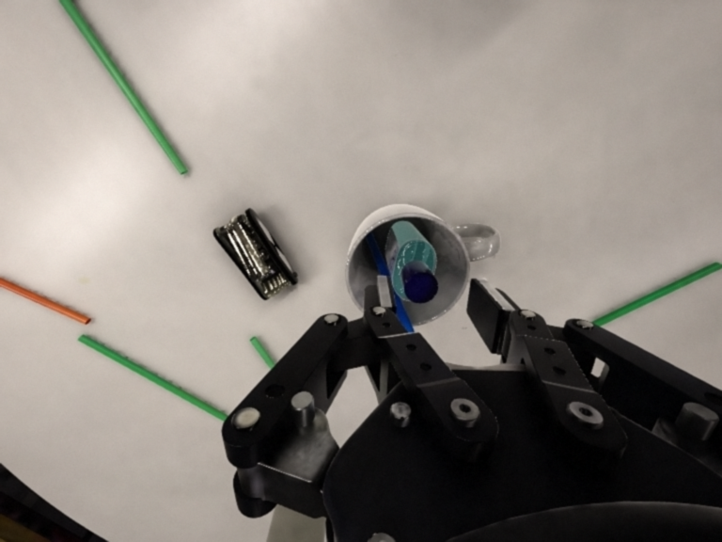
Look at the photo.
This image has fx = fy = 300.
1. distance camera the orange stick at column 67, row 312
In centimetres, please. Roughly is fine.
34 cm from the camera.
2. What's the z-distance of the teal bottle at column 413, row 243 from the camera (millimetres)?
219 mm from the camera.
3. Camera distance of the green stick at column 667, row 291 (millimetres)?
The green stick at column 667, row 291 sits about 324 mm away.
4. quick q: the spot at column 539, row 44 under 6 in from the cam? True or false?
False.
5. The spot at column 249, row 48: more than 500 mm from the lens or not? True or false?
False.
